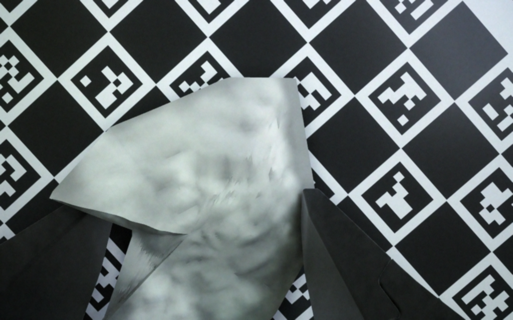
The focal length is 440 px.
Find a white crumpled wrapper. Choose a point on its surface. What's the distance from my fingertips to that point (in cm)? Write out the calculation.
Where the fingertips would meet: at (201, 206), depth: about 11.4 cm
White crumpled wrapper: at (220, 147), depth: about 10.9 cm
Forward = object depth - fingertip depth = 10.9 - 11.4 = -0.5 cm
Right of the fingertips: about 0.5 cm
Down from the fingertips: about -1.5 cm
Total distance = sqrt(forward^2 + right^2 + down^2) = sqrt((-0.5)^2 + 0.5^2 + (-1.5)^2) = 1.7 cm
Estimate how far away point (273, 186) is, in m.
0.114
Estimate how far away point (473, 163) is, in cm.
12.5
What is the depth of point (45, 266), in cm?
8.3
